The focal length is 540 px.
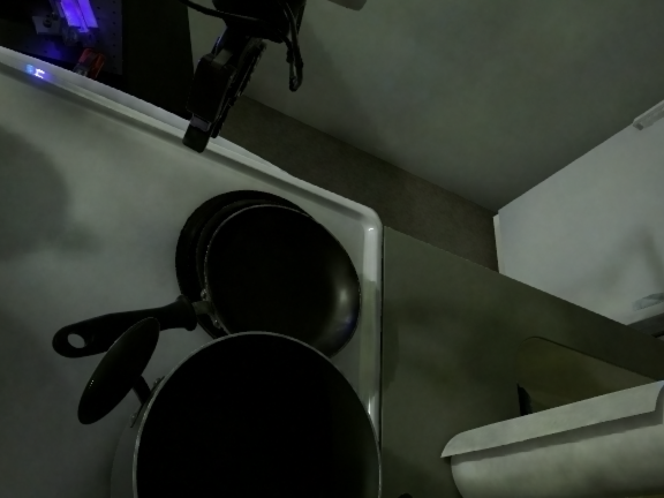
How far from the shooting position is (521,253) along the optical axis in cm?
227.0

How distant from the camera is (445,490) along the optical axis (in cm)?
66.0

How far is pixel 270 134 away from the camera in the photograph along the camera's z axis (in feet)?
6.793

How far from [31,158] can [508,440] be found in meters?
0.608

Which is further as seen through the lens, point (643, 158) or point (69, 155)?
point (643, 158)

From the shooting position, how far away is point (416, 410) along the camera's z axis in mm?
690

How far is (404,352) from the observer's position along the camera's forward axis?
72.2 cm

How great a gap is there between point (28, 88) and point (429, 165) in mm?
1924

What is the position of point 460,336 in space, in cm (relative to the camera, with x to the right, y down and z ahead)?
(18.9, 12.8, 79.2)

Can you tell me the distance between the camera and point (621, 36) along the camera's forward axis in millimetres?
1780

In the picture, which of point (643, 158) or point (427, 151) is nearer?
point (643, 158)

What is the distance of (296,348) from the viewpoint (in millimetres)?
524

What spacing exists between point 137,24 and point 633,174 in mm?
1713

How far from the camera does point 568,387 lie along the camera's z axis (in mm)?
1062

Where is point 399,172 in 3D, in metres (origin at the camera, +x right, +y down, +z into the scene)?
(0.298, -0.339, 2.377)

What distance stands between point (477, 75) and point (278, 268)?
1.554 m

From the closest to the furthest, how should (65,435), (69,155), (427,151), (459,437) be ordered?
(65,435) → (69,155) → (459,437) → (427,151)
